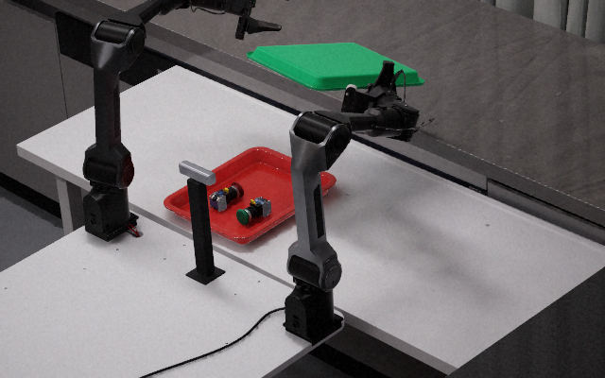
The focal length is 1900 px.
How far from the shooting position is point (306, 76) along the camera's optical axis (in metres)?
3.87

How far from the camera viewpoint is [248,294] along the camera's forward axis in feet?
12.57

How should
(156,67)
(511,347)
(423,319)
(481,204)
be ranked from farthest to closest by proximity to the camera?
(156,67) → (481,204) → (423,319) → (511,347)

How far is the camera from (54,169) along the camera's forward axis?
433.7cm

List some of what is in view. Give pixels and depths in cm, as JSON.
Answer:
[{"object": "green button", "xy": [254, 207], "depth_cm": 405.2}, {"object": "red button", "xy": [222, 200], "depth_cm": 408.9}]

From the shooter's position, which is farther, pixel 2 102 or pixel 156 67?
pixel 2 102

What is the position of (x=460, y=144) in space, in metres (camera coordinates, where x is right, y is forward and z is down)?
(0.342, 4.101, -0.097)

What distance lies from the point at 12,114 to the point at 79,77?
1.371 feet

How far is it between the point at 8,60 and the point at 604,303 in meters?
2.30

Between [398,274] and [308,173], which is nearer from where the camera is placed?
[308,173]

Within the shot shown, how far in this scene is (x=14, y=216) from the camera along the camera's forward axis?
557.0 cm

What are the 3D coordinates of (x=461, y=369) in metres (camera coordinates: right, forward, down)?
(0.286, 3.408, 0.325)

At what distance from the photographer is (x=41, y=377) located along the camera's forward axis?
363.4cm

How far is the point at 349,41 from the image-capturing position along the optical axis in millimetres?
4553

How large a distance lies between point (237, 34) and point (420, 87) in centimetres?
46.4

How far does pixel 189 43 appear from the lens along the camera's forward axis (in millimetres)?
4627

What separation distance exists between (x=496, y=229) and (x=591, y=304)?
18.06 inches

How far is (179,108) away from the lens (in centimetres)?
451.6
